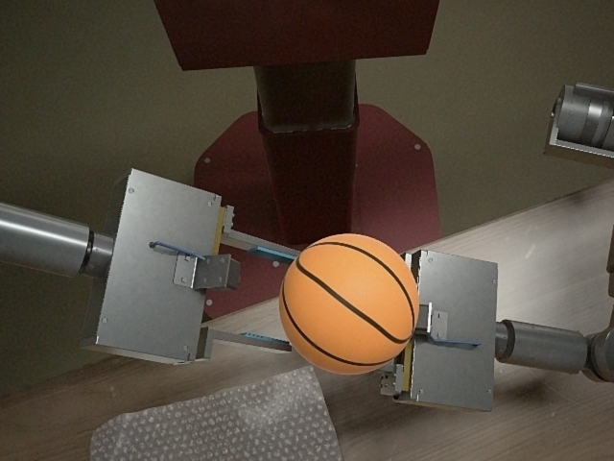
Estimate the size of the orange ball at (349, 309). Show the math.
Physical span ≈ 11.5 cm
Edges: (349, 234), (349, 374)
Span in the image = 374 - 234 = 140 px
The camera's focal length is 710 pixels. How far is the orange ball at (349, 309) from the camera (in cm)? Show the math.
Distance = focal length · physical span / span in the image = 710 · 11.5 / 140 = 58.3 cm
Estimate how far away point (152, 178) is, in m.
0.583
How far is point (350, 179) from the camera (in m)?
1.133
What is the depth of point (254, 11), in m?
0.663
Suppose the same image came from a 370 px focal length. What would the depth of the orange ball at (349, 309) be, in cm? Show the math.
Distance = focal length · physical span / span in the image = 370 · 11.5 / 140 = 30.4 cm
